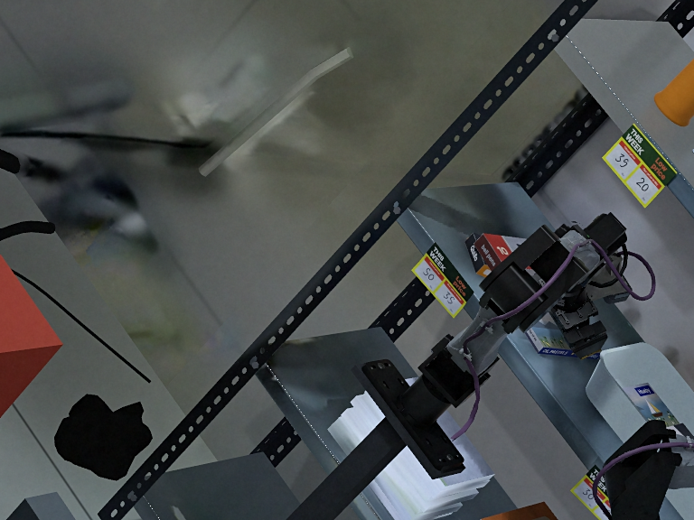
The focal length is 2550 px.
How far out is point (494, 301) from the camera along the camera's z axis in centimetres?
352.5

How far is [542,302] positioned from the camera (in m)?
3.516

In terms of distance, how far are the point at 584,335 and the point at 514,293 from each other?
0.401 meters

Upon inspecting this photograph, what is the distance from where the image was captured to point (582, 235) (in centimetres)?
371.2

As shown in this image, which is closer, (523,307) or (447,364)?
(523,307)

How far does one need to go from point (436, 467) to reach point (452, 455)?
0.155ft

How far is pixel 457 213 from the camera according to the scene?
13.311 feet

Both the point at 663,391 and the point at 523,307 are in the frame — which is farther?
the point at 663,391

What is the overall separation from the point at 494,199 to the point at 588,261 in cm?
54.7

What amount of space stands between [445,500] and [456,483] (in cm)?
5.4

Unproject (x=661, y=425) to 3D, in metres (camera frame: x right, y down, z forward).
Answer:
(0.421, 0.222, 3.416)

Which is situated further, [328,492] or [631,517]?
[328,492]

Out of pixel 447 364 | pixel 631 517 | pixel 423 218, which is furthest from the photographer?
pixel 423 218

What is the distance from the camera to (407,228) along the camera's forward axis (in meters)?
3.964

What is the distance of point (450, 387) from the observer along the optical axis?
3.754 meters

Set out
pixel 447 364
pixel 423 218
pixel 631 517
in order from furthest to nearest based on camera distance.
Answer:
pixel 423 218 > pixel 447 364 > pixel 631 517

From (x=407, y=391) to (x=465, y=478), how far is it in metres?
0.330

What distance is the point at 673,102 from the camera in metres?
3.800

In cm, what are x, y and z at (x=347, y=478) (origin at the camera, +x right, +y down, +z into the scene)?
(0.1, 32.8, 384.0)

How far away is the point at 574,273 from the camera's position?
3508 millimetres

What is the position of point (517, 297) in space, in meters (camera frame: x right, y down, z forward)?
(0.233, 0.051, 3.496)

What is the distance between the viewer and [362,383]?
3791 millimetres

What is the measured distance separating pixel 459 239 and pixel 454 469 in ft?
1.355
